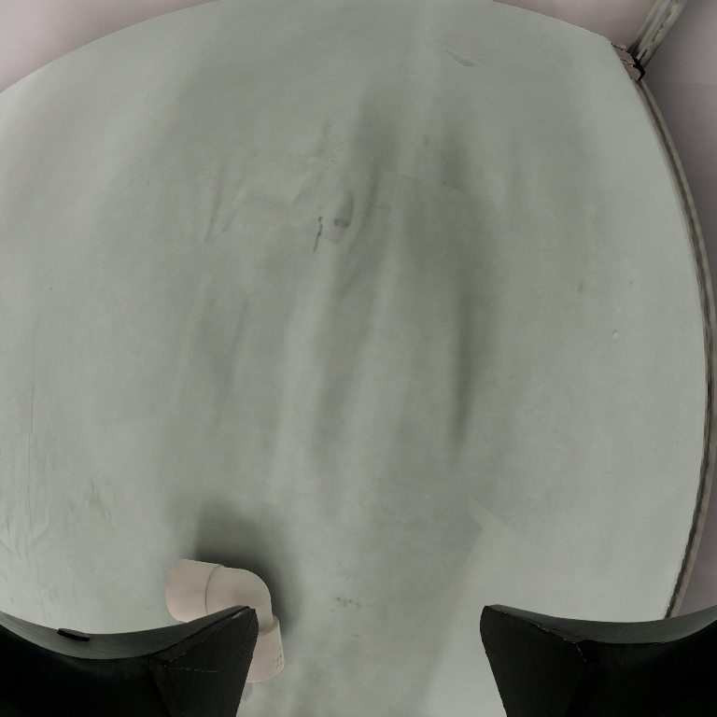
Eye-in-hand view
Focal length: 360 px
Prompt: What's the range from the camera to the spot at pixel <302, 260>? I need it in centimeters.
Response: 17.4 cm

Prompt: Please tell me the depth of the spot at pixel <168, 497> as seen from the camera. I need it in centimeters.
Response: 15.9 cm

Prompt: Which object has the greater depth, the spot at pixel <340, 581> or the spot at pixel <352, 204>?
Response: the spot at pixel <352, 204>

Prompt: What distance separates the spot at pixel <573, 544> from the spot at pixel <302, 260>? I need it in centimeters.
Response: 20.3 cm

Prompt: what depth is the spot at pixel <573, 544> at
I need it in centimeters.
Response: 14.6 cm

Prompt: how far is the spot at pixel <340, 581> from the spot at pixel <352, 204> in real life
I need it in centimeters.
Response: 18.9 cm

